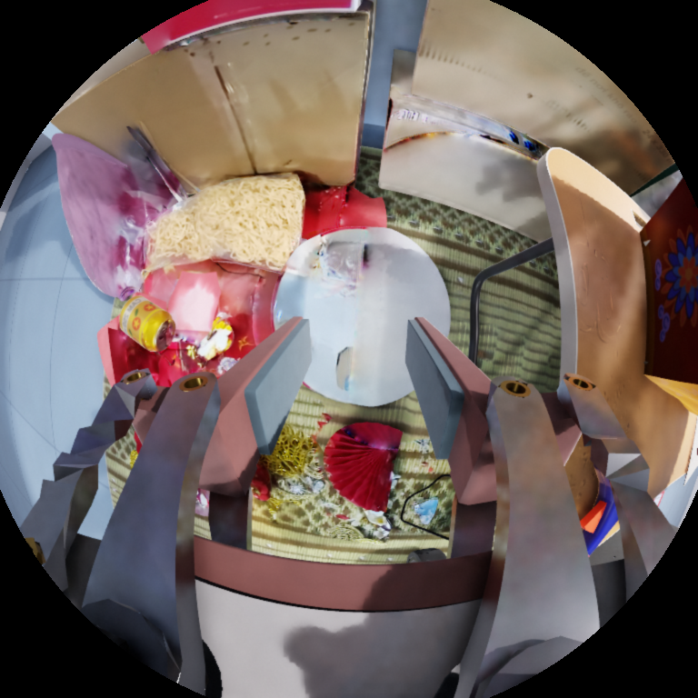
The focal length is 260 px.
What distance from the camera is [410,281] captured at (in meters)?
0.377

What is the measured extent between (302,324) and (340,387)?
11.46 inches

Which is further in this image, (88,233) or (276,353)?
(88,233)

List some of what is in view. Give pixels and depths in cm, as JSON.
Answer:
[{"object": "small red fan", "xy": [351, 462], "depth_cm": 36.5}]

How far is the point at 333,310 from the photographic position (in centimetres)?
36.9

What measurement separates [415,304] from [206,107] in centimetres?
41.8

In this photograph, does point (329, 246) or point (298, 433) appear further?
point (298, 433)

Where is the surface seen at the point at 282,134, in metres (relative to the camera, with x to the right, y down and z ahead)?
(-0.093, -0.297, 0.265)

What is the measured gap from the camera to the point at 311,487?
384mm

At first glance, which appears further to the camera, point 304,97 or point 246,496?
point 304,97

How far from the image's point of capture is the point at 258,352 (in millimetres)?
70

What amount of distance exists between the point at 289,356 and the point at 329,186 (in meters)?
0.420

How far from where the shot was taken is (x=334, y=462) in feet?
1.189

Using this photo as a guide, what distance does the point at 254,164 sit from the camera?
327 mm

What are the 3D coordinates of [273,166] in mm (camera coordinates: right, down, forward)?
(-124, -297, 337)

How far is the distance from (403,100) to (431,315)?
1.047 ft

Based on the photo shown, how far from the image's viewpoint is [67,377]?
37.5cm

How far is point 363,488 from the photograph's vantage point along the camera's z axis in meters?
0.361
